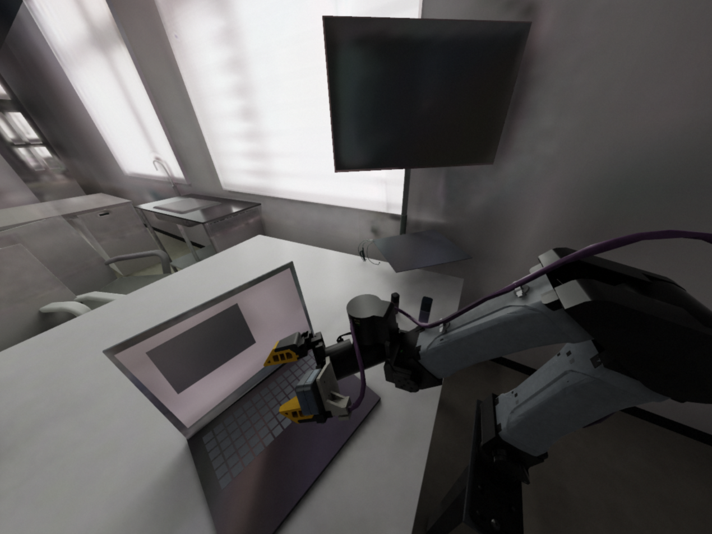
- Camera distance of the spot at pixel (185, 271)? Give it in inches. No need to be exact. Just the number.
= 41
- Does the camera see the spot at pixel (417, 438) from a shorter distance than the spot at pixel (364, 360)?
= No
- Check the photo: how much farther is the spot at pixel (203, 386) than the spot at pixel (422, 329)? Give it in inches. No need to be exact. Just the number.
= 5
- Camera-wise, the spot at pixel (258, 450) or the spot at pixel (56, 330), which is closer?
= spot at pixel (258, 450)
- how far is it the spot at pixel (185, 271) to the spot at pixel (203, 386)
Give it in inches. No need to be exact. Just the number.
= 32
